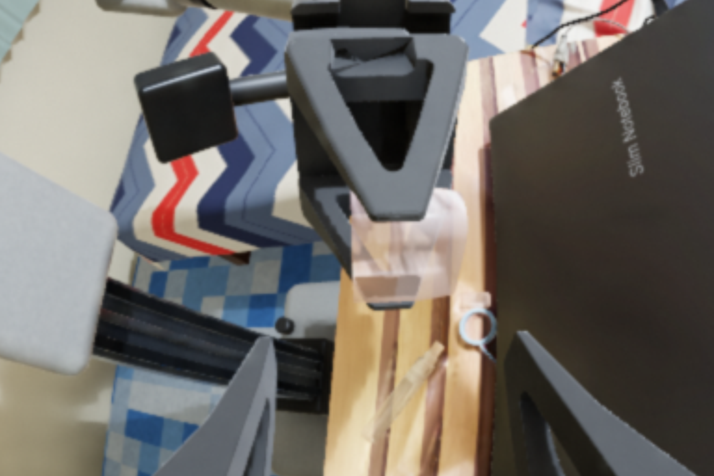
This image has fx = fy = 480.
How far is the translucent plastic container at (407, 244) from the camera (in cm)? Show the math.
True size ~ 3.2 cm
Opposite edges: (351, 247), (466, 242)
Size in pixels = sqrt((466 - 351)**2 + (247 - 242)**2) = 115 px
Depth = focal length * true size / size in pixels = 480 * 3.2 / 115 = 13.4 cm
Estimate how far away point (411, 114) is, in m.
0.191
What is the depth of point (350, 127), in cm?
14.5
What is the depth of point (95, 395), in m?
1.530
